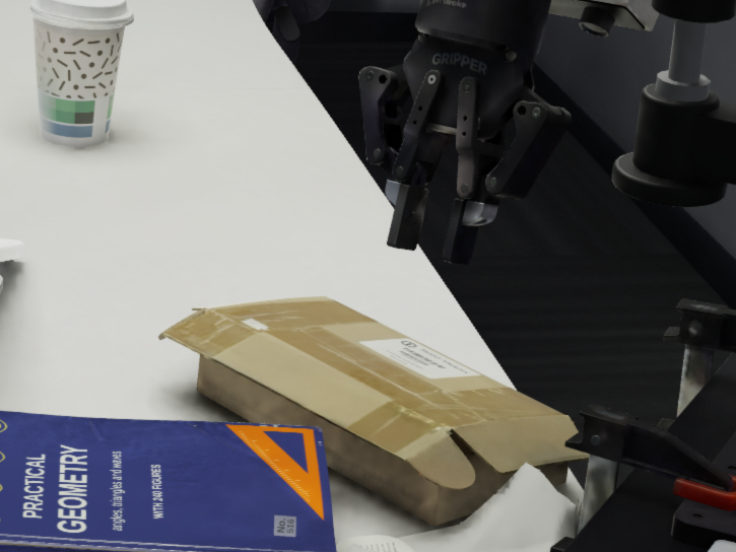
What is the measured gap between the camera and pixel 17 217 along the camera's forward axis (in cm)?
237.1

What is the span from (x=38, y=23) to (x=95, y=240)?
26.2 centimetres

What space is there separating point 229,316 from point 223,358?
0.06 m

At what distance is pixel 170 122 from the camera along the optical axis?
2629 mm

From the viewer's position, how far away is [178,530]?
177.8cm

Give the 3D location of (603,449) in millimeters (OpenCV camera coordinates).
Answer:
(134, 98, 1653)

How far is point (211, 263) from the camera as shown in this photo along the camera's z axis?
2.31 meters

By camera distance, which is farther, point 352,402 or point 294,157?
point 294,157

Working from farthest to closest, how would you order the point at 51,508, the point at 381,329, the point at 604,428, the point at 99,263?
the point at 99,263 → the point at 381,329 → the point at 51,508 → the point at 604,428

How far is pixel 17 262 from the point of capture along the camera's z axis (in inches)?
89.77

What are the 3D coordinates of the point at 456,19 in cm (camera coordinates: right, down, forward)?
(5.0, -14.5, 165.0)

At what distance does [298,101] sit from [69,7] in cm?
30.5

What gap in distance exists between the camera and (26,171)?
2473 millimetres

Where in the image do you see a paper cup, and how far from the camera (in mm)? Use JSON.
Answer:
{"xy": [75, 64], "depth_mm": 2505}

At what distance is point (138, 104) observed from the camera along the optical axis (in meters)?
2.67

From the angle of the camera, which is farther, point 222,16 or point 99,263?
point 222,16

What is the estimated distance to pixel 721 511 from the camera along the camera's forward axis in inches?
63.71

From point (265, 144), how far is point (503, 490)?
77.1cm
